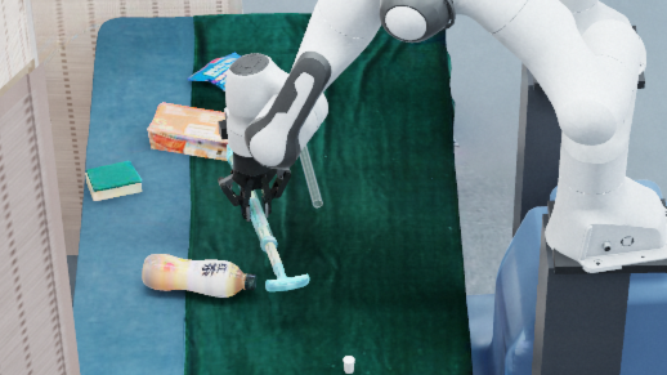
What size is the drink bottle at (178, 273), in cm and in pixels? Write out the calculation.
True size: about 18.4 cm
Opposite edges: (143, 270), (244, 281)
Apparent size = sqrt((244 - 143)^2 + (281 - 270)^2) = 102 px
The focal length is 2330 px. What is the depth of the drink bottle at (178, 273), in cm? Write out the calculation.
Distance = focal length * true size / apparent size = 2330 * 18.4 / 102 = 420.3 cm
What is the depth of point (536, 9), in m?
3.679
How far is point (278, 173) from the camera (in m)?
4.197
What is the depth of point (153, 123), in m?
4.520
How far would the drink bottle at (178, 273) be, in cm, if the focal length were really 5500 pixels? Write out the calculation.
Distance = focal length * true size / apparent size = 5500 * 18.4 / 102 = 992.2 cm
